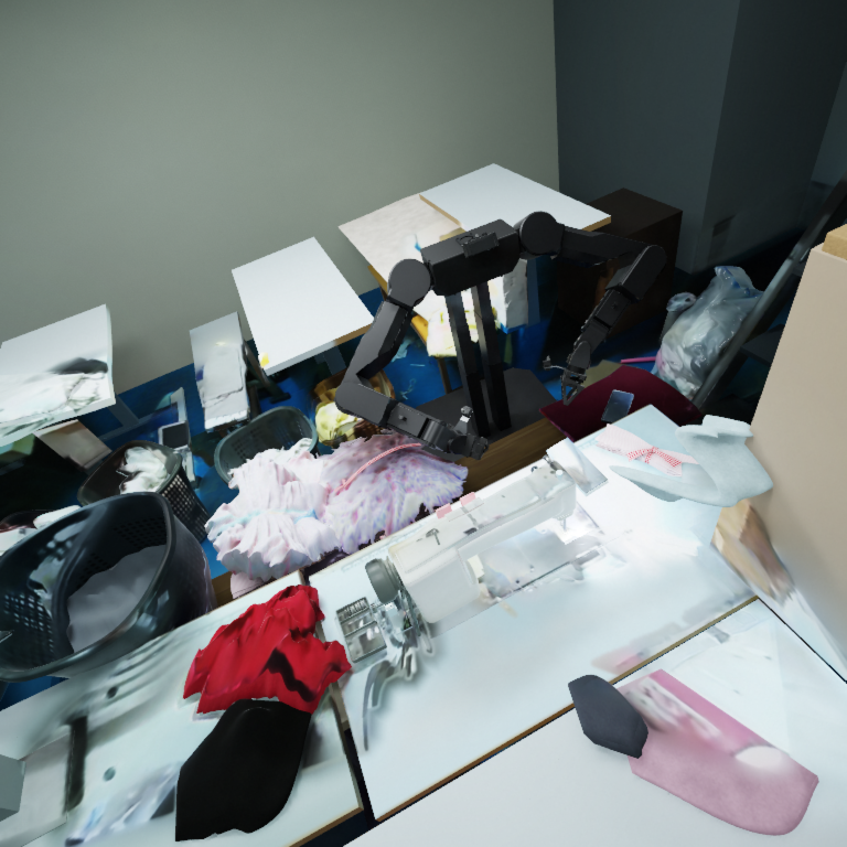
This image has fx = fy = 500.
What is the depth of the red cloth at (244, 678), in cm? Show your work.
Actual size ≈ 28.6 cm
Endpoints: (198, 702), (320, 639)
Size in the image = √((320 − 198)² + (702 − 639)²) = 137 px
Depth = focal length × actual size / size in the image = 500 × 28.6 / 137 = 104.4 cm
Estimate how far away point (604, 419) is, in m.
1.751
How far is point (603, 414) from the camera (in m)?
1.770
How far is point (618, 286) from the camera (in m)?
1.505
